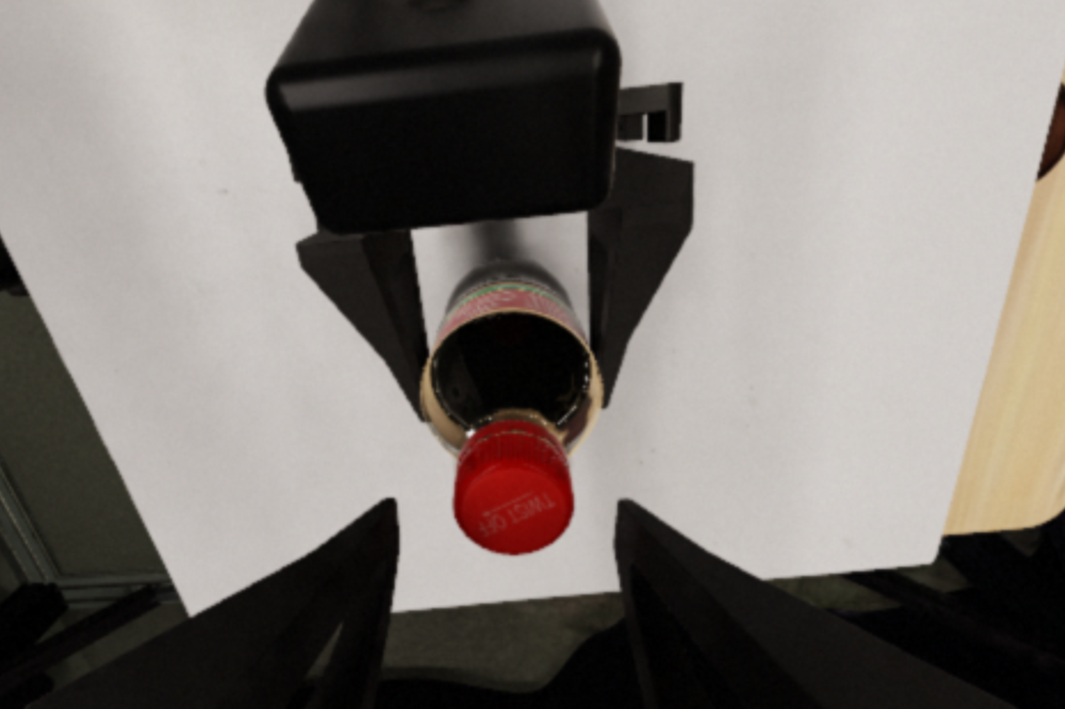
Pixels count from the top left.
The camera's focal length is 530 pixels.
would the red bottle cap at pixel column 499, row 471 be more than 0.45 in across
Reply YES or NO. YES
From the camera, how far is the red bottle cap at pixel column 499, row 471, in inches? Looks like 4.8 in.
